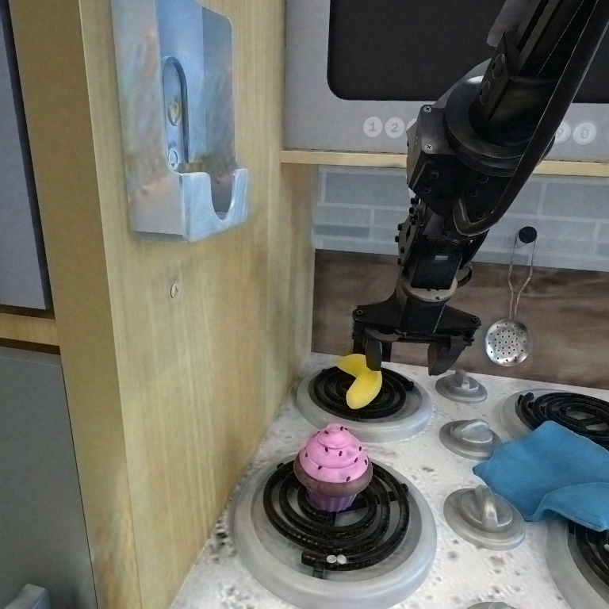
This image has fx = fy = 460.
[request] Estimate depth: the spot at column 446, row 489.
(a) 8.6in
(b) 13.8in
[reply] b
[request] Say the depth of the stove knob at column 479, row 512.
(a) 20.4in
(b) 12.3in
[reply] b
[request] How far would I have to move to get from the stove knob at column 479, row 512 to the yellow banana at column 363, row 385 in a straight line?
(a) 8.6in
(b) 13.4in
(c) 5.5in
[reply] c
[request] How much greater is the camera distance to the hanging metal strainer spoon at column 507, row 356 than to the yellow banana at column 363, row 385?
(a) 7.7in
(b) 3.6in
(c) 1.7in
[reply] b
